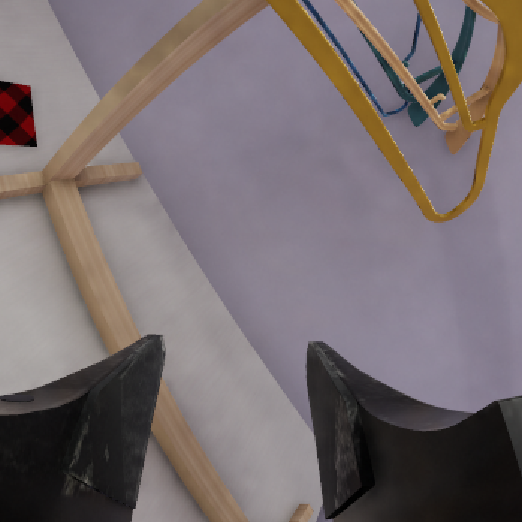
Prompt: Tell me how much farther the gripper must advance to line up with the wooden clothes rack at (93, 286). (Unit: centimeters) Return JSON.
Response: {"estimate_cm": 17.7}

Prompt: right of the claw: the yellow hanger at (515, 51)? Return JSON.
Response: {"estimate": true}

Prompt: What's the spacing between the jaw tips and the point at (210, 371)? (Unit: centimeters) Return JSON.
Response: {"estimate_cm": 41.0}

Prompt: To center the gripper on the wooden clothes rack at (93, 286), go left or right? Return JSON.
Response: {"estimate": "left"}

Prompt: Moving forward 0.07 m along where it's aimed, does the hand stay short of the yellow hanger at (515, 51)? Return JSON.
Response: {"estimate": true}

